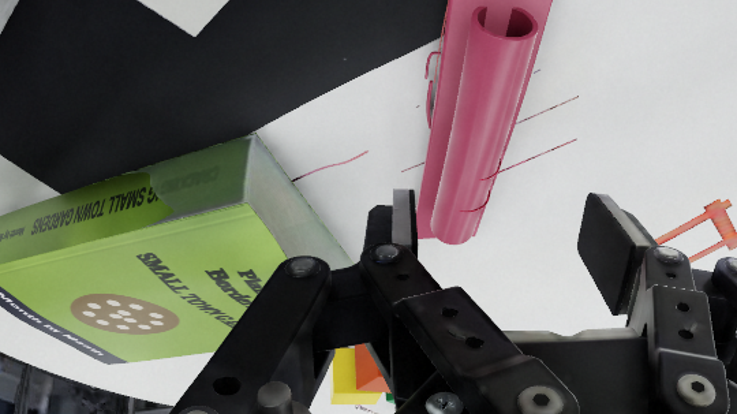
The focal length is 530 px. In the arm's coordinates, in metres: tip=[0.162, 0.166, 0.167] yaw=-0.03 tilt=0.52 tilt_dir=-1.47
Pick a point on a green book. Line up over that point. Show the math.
Green book: pixel (194, 235)
Going straight down, the gripper lands at: (457, 40)
Error right in the image: about -0.132 m
Error up in the image: about -0.080 m
Image right, in the arm's axes = (cos(yaw), sin(yaw)) = (cos(-0.03), sin(-0.03)) = (1.000, -0.030)
Image up, in the arm's axes = (-sin(yaw), cos(yaw)) = (0.030, 1.000)
Move = error right * image right + error up * image up = -0.132 * (1.000, -0.030) + (-0.080) * (0.030, 1.000) = (-0.134, -0.076) m
Goal = tip + move = (0.162, 0.166) + (-0.134, -0.076) = (0.028, 0.090) m
Distance to move = sqrt((-0.134)^2 + (-0.076)^2) = 0.154 m
Lined up before moving (within 0.02 m)? 0.154 >= 0.02, so no
